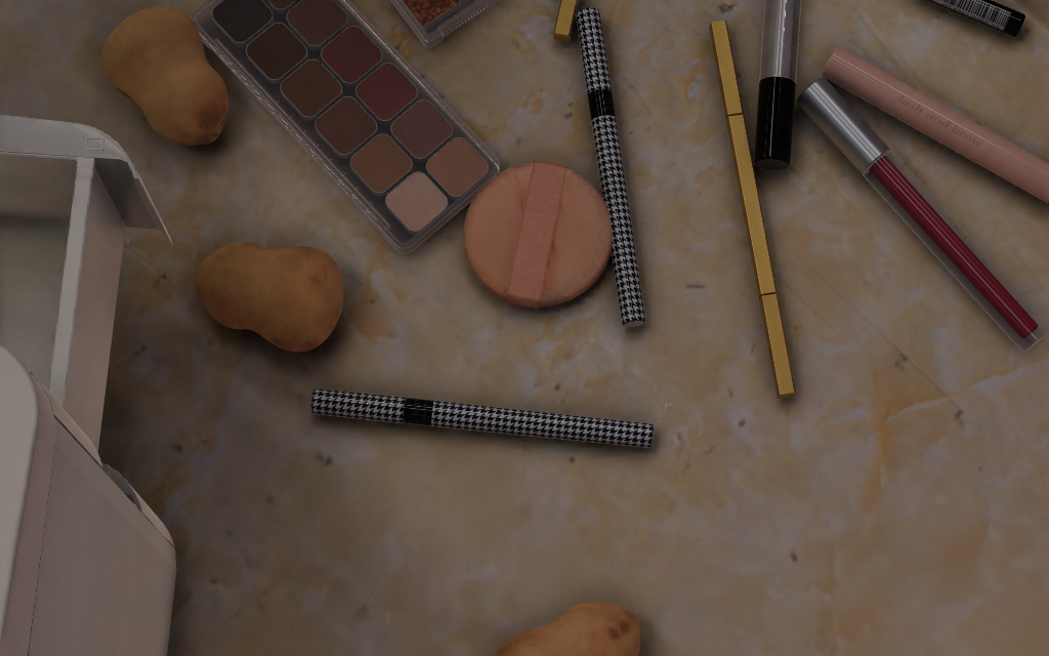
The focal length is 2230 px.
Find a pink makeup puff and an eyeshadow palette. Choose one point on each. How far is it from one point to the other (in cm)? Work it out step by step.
Pink makeup puff: pixel (556, 223), depth ≈ 86.6 cm
Eyeshadow palette: pixel (315, 68), depth ≈ 87.7 cm
Offset across the image ≈ 11.3 cm
Depth offset = 87.7 − 86.6 = 1.1 cm
Distance = √(offset across the image² + depth offset²) = √(11.3² + 1.1²) = 11.4 cm
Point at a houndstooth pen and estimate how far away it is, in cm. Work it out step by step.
Pixel: (452, 417)
Edge pixels: (404, 410), (653, 435)
Size in pixels = √((653 − 404)² + (435 − 410)²) = 250 px
Actual size ≈ 9.5 cm
Distance = focal length × actual size ÷ size in pixels = 2230 × 9.5 ÷ 250 = 84.7 cm
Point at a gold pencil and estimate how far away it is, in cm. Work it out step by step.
Pixel: (741, 158)
Edge pixels: (734, 114), (767, 295)
Size in pixels = √((767 − 734)² + (295 − 114)²) = 184 px
Actual size ≈ 7.4 cm
Distance = focal length × actual size ÷ size in pixels = 2230 × 7.4 ÷ 184 = 89.7 cm
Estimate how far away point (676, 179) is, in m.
0.881
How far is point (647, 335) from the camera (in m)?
0.865
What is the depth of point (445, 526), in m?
0.845
